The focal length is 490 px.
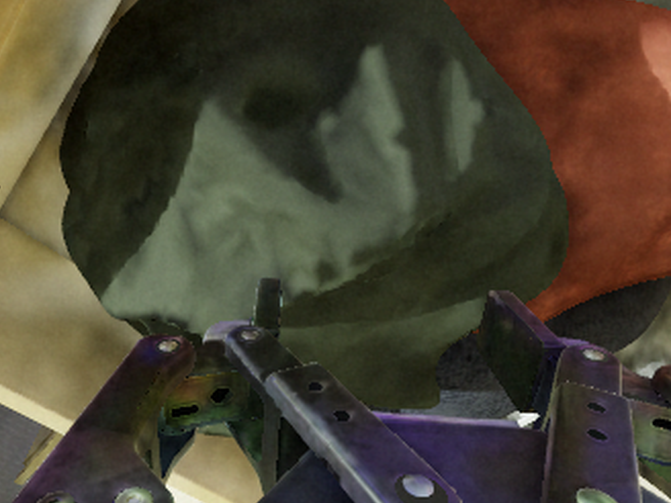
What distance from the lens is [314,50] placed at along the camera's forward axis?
19.1 cm

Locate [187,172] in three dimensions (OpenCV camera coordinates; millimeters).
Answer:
(-62, -31, 192)

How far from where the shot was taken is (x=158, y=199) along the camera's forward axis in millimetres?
200

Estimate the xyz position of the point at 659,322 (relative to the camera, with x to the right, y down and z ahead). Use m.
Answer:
(0.214, 0.052, 0.369)

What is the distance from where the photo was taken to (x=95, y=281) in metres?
0.212

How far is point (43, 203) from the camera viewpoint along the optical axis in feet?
1.049

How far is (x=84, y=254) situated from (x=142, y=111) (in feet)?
0.237

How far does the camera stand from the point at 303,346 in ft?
0.714

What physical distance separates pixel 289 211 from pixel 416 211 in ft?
0.149

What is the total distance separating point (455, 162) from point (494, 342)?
69 mm

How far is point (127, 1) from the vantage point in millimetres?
284

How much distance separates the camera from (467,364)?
31.7 cm

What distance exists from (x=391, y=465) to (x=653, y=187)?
0.754 ft

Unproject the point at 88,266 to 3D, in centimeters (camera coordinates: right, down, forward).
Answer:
(-11.8, 0.8, 21.2)

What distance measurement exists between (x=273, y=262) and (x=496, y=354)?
81mm

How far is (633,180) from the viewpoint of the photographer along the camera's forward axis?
0.254 metres

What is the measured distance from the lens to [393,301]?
218mm

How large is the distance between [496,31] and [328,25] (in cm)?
9.4
